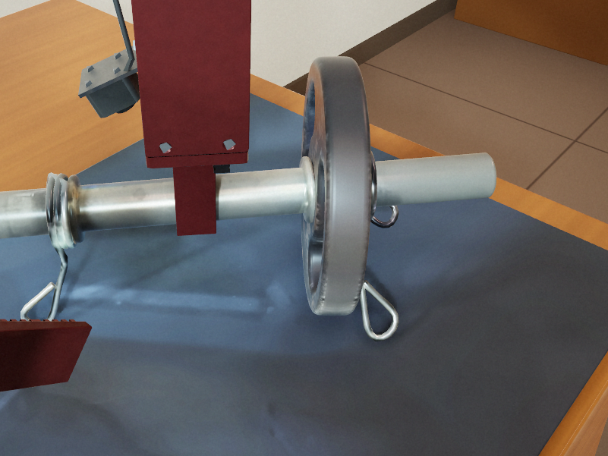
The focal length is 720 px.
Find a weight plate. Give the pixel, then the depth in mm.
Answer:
[332,259], 365 mm

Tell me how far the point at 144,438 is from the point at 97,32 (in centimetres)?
51.2

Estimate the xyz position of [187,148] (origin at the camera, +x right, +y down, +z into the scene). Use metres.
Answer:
(-0.049, -0.033, 0.297)

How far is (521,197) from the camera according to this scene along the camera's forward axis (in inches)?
22.06

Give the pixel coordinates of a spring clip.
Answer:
(61, 231)

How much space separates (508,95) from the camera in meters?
2.226

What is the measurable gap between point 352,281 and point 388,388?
7.5cm

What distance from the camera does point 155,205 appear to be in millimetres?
399

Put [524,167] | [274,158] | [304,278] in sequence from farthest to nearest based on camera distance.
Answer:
[524,167] → [274,158] → [304,278]

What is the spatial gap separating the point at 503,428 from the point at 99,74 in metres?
0.280

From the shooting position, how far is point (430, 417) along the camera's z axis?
39.7cm

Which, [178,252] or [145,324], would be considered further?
[178,252]

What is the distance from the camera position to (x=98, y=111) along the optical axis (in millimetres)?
355

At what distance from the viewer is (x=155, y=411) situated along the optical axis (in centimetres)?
38.6

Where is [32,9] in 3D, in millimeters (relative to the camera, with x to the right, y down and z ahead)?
(-306, -247, 788)

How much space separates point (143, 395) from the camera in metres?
0.393

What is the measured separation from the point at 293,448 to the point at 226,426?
3.7 cm

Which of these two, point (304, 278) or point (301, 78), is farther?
point (301, 78)

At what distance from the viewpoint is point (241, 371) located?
0.412 meters
